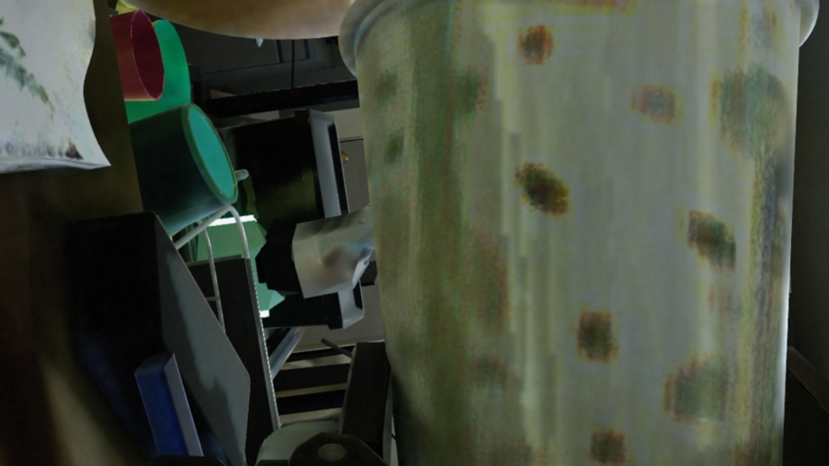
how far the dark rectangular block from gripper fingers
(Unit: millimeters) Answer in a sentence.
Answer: Distance from the claw tips to the dark rectangular block is estimated at 211 millimetres.
